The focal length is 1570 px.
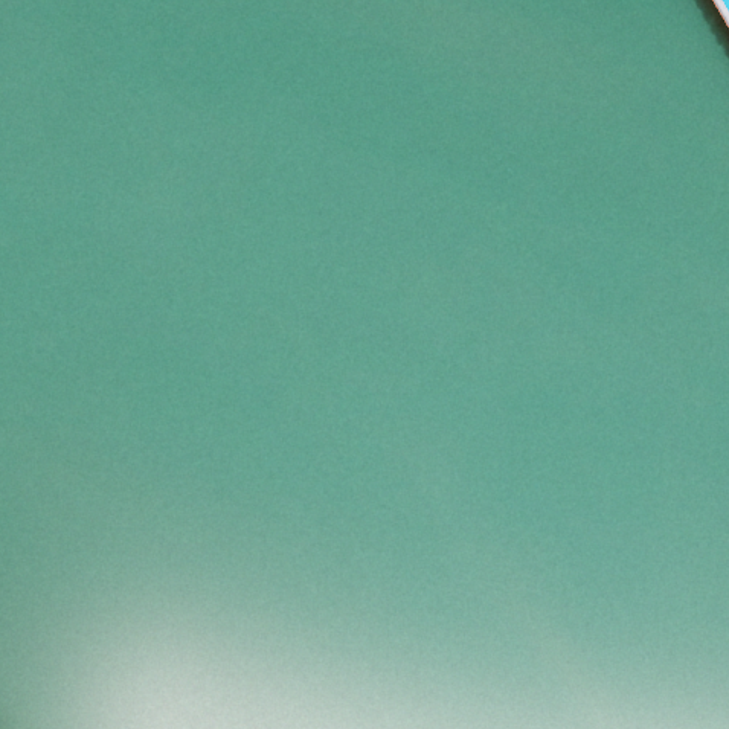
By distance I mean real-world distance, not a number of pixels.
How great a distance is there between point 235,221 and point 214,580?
0.135 feet

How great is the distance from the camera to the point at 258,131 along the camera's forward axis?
0.183m

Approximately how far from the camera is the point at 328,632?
16.6cm

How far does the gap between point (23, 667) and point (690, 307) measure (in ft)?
0.272

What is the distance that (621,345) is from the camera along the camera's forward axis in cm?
17.6

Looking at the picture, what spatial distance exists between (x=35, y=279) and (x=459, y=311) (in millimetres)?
48

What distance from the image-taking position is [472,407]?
174 mm

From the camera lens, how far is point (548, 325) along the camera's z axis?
0.177m

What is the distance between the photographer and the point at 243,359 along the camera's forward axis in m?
0.175

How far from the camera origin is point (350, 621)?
0.545ft

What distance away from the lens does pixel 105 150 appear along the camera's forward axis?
0.182 meters

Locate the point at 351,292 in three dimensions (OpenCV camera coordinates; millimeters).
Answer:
(-2, -8, 177)

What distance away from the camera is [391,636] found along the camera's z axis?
0.543 feet

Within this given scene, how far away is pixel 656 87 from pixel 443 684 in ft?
0.240

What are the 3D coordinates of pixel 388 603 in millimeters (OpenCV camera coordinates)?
(3, 25, 167)

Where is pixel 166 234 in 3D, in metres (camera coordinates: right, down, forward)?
(-0.022, -0.015, 0.179)
